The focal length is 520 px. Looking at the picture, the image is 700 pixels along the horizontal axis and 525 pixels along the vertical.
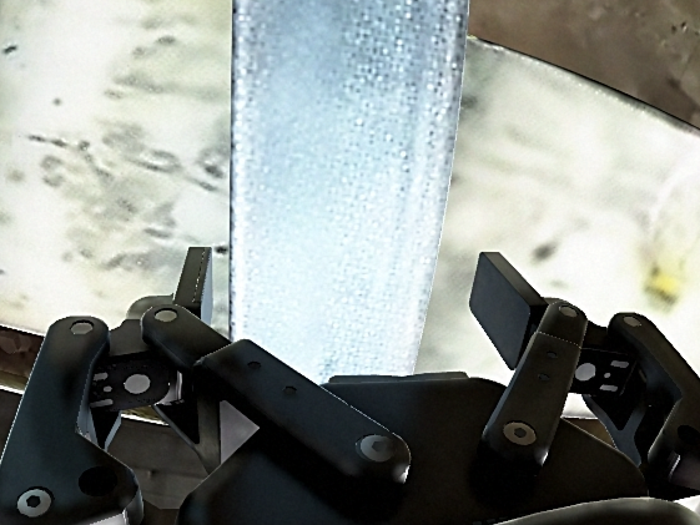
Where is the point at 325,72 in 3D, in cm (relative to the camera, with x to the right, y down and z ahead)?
(-0.6, -5.8, 15.2)

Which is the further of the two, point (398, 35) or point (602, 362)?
point (398, 35)

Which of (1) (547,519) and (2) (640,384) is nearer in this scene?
(1) (547,519)

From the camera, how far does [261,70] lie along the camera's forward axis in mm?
148

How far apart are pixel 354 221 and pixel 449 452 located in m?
0.103

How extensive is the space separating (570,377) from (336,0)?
0.396 ft

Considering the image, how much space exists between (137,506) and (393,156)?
0.433 ft

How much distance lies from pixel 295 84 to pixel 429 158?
0.051 metres

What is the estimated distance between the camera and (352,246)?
179 millimetres

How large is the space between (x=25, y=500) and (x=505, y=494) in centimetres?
7.3

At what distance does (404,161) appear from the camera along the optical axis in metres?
0.169

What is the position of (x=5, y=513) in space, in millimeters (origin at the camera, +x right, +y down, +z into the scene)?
(-46, 36, 54)

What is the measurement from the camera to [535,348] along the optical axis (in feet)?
0.338

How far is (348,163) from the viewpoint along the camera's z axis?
0.166m

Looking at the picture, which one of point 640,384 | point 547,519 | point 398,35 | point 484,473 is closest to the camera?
point 547,519

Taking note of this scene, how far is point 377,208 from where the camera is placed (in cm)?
17.5

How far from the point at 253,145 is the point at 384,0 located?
62 mm

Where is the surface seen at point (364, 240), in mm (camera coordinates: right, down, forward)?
(5, -8, 179)

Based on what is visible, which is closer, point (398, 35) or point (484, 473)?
point (484, 473)

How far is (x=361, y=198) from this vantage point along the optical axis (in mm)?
172

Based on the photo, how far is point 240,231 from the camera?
170 mm

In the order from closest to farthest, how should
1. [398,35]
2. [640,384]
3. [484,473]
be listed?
[484,473], [640,384], [398,35]

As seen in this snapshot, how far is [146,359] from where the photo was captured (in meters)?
0.103
